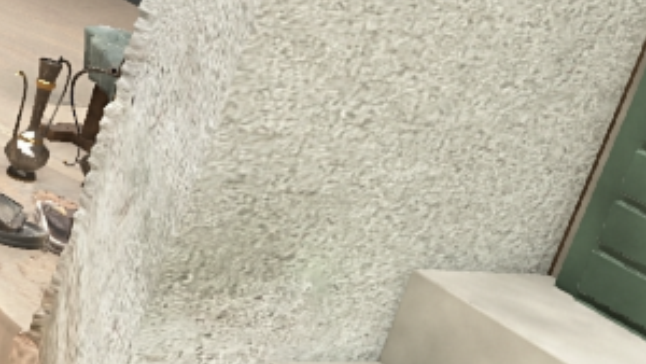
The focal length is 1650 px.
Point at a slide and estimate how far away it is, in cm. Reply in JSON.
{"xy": [9, 225], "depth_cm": 334.5}
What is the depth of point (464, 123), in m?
2.901
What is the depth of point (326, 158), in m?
2.749
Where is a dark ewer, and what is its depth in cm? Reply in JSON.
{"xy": [26, 158], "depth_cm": 376.7}
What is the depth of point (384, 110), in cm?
277.2
